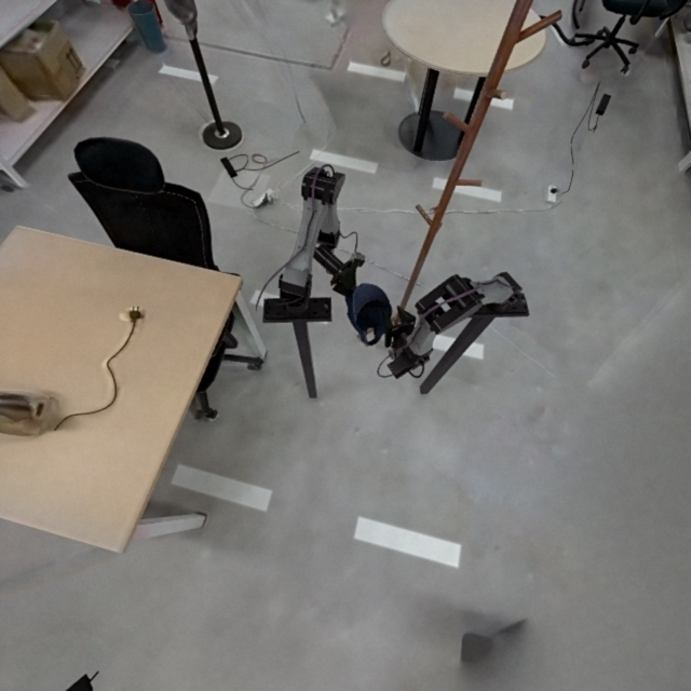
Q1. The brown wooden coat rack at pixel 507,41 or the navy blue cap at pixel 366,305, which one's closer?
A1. the brown wooden coat rack

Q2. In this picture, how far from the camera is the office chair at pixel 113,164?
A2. roughly 1.14 m

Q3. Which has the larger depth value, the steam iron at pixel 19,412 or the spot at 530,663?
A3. the spot at 530,663

